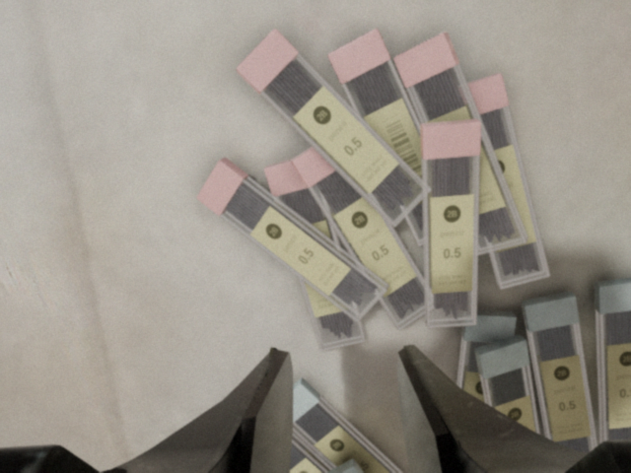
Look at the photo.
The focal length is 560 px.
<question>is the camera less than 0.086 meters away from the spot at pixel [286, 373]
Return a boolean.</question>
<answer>false</answer>
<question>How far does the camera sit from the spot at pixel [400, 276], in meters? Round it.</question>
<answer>0.20 meters</answer>
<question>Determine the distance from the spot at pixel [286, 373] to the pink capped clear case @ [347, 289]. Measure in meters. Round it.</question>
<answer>0.06 meters</answer>
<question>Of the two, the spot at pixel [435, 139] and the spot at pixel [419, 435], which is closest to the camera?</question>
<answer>the spot at pixel [419, 435]</answer>
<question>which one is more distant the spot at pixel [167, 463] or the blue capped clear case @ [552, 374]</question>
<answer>the blue capped clear case @ [552, 374]</answer>
